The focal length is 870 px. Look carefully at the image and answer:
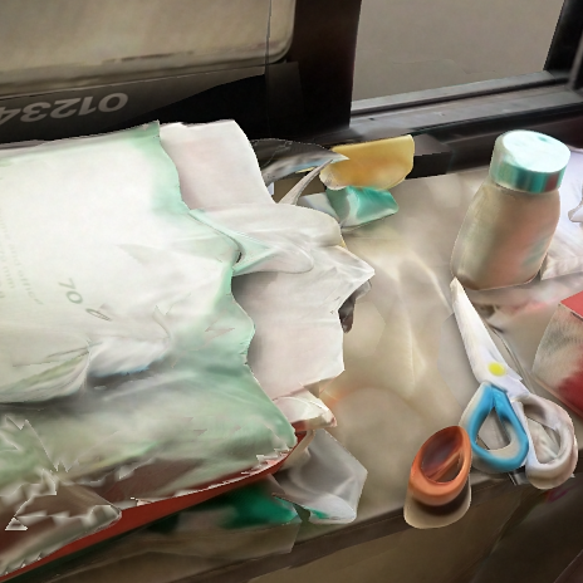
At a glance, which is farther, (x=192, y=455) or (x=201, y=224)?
(x=201, y=224)

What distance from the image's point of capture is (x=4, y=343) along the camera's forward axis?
0.341 m

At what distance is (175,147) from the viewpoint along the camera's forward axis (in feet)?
1.615

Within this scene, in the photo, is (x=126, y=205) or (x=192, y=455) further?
(x=126, y=205)

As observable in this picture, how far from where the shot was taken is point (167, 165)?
0.460 metres

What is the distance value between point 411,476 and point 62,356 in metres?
0.181

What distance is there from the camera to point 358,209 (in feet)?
1.862

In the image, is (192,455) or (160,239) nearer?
(192,455)

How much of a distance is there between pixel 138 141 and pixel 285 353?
16.9cm

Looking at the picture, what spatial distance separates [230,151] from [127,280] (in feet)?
0.399

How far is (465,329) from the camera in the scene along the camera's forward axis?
514mm

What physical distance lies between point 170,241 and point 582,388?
0.240 meters

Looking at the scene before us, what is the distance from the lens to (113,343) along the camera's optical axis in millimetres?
354

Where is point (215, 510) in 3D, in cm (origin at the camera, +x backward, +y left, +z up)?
(-39.3, 3.4, -9.9)

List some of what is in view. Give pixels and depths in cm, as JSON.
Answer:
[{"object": "bottle", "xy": [498, 219], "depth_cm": 51.1}, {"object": "orange tape roll", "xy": [442, 474], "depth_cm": 44.0}]

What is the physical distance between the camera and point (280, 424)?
328mm

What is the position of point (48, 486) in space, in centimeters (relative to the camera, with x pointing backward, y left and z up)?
(-33.0, 9.2, -7.4)

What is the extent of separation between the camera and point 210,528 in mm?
387
